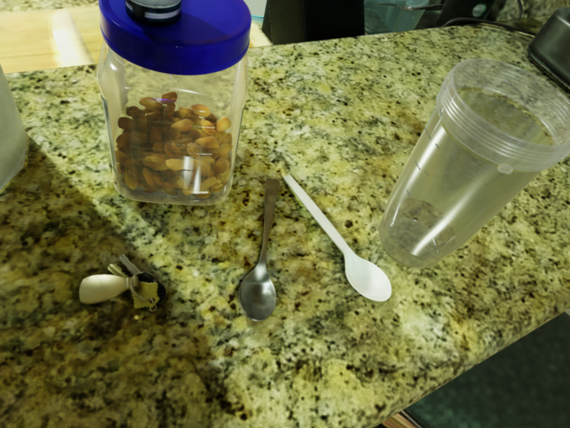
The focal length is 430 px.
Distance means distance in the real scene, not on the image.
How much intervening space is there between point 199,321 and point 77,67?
36.2 centimetres

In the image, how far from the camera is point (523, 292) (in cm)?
44.8

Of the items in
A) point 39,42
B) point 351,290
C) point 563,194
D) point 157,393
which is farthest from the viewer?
point 39,42

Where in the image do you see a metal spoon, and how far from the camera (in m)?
(260,283), 0.389 m

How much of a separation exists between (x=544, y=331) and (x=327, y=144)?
616 millimetres

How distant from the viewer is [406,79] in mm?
658

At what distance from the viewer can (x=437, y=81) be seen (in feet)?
2.209

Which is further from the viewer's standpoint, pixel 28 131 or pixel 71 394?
pixel 28 131

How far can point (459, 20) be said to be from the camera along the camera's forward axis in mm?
834

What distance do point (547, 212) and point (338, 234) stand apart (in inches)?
11.46

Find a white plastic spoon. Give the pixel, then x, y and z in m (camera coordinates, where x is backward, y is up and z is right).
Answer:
(366, 285), at (-0.410, -0.068, 0.077)

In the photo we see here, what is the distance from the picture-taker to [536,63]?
78.3 cm

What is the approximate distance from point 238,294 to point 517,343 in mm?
648

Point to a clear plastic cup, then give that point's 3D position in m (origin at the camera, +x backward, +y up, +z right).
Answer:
(489, 153), at (-0.294, 0.041, 0.139)

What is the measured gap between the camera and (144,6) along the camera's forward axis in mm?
288

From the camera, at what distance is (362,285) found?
40.9 cm

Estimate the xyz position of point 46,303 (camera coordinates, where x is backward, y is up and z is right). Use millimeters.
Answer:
(-342, -71, -190)

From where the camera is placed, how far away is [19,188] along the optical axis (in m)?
0.401

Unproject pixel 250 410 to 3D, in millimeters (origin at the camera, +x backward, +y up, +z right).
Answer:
(-325, -147, -26)
